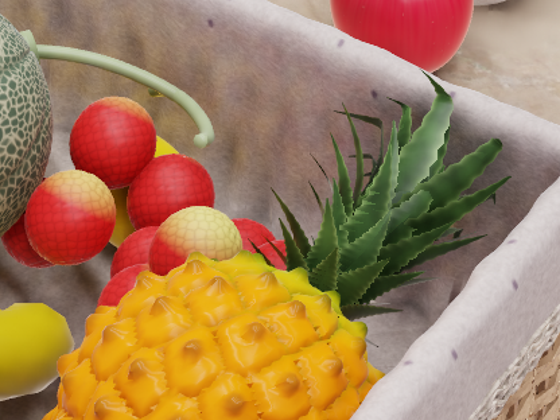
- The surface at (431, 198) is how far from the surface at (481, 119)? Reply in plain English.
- My estimate is 4.0 centimetres.
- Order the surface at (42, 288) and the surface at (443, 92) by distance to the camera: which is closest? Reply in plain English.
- That's the surface at (443, 92).
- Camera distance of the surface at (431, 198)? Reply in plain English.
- The surface at (431, 198) sits about 64.9 centimetres away.
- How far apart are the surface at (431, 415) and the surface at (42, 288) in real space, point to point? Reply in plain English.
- 24.6 centimetres
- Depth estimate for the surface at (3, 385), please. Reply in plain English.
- 65.8 centimetres or so.
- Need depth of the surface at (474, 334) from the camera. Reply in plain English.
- I'd say 59.2 centimetres.
